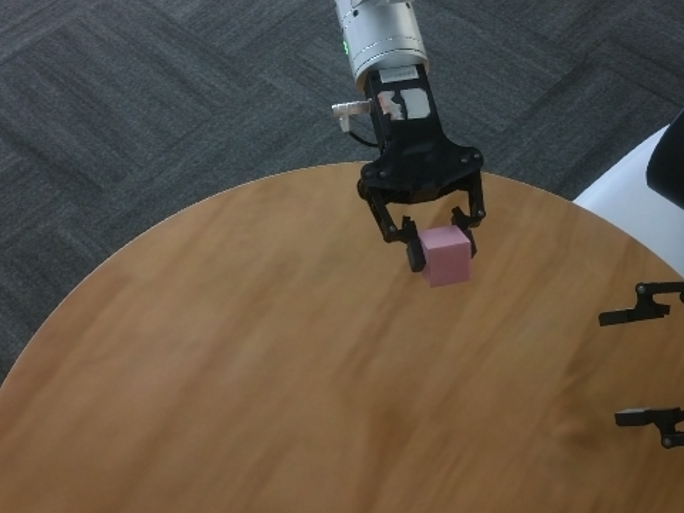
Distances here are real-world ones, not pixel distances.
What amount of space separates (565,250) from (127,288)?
1.186 feet

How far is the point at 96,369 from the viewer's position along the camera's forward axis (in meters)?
0.703

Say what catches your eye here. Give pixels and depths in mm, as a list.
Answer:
- pink building block (442,262): 609 mm

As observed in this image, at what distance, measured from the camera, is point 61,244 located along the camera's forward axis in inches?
69.47

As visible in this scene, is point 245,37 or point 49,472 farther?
point 245,37

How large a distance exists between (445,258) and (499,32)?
1.529 m

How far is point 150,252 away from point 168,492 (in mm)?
216

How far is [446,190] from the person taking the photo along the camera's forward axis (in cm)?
65.6

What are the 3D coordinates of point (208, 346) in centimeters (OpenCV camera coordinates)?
(-10.5, 7.1, 70.7)

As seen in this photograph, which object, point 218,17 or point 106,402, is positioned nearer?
point 106,402

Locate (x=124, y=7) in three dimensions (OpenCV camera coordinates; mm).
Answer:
(-526, -602, 2176)

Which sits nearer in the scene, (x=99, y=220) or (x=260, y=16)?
(x=99, y=220)

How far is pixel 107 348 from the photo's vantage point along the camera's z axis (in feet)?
2.341

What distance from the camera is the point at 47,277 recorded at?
172.1 cm

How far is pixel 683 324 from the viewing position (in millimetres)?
687

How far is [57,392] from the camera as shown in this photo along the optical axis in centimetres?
69.4

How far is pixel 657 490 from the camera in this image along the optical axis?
61.4cm

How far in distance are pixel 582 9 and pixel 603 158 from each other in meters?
0.452
